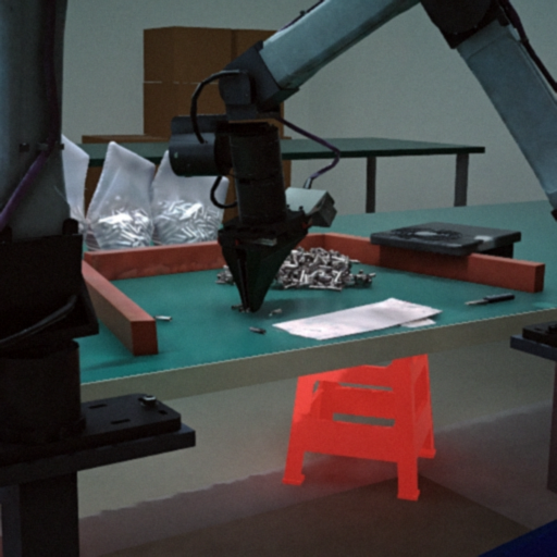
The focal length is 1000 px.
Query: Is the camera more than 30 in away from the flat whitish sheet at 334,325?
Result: Yes
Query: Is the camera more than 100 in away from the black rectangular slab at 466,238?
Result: No
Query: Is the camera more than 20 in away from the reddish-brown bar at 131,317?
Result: Yes
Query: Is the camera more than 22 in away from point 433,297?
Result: Yes
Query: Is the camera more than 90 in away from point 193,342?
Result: No
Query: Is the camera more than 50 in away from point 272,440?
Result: Yes
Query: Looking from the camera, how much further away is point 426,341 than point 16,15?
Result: Approx. 19.9 in
